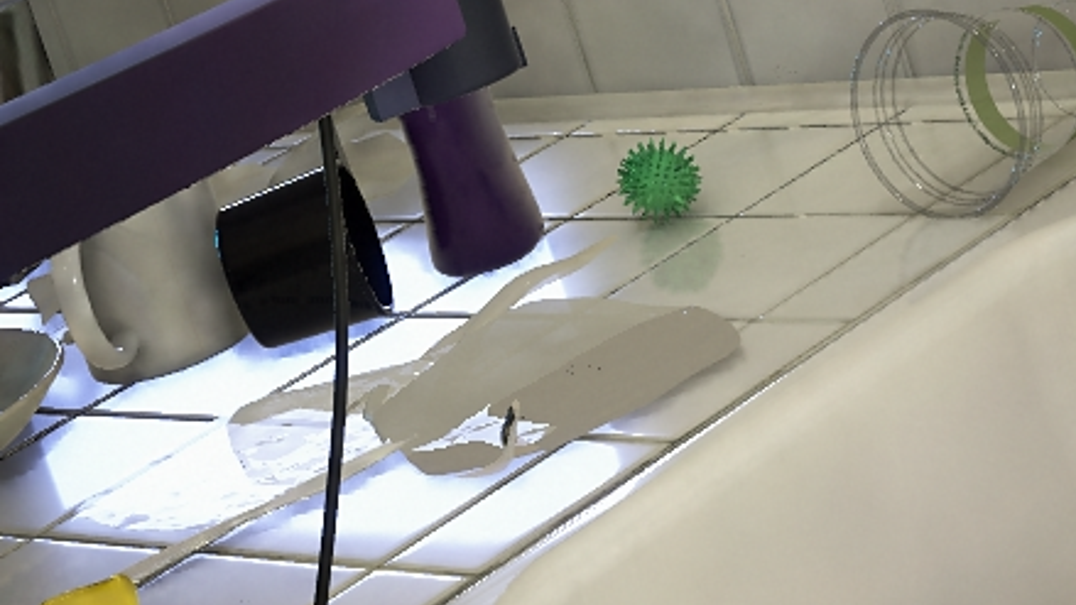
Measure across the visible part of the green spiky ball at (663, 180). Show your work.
Physical size ≈ 3.6 cm
Opposite edges: (617, 180), (695, 180)
Apparent size = 695 - 617 = 78 px
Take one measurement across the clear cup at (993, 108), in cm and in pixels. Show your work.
Physical size ≈ 8.5 cm
Opposite edges: (986, 9), (1001, 200)
Apparent size = √((1001 - 986)² + (200 - 9)²) = 192 px
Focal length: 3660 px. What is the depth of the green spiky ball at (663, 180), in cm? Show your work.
Distance = focal length × physical size / apparent size = 3660 × 3.6 / 78 = 168.9 cm
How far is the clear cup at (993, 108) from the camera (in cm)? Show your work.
Distance = focal length × physical size / apparent size = 3660 × 8.5 / 192 = 162.0 cm
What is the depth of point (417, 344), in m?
1.63
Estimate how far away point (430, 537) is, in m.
1.39
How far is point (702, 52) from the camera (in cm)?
185.4
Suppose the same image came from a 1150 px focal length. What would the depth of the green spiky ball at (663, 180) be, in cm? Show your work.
Distance = focal length × physical size / apparent size = 1150 × 3.6 / 78 = 53.1 cm
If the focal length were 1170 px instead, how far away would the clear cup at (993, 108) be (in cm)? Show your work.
Distance = focal length × physical size / apparent size = 1170 × 8.5 / 192 = 51.8 cm
